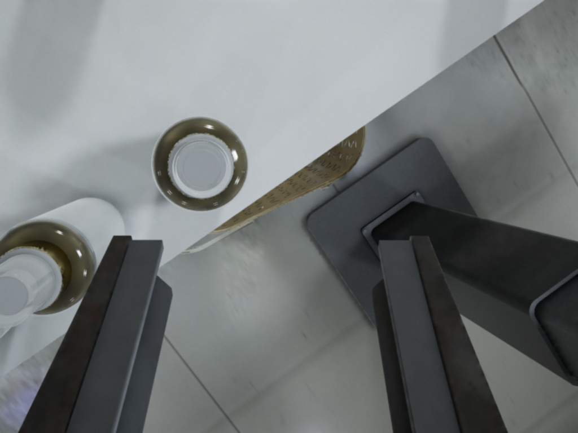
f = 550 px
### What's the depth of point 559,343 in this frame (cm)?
Close to 79.4 centimeters.

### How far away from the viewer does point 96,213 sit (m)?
About 0.294 meters from the camera.

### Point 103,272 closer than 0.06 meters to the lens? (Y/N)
N

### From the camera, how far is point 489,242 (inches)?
That's 41.1 inches.

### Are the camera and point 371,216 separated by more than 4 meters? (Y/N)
N

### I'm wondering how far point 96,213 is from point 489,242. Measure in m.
Approximately 0.891 meters.

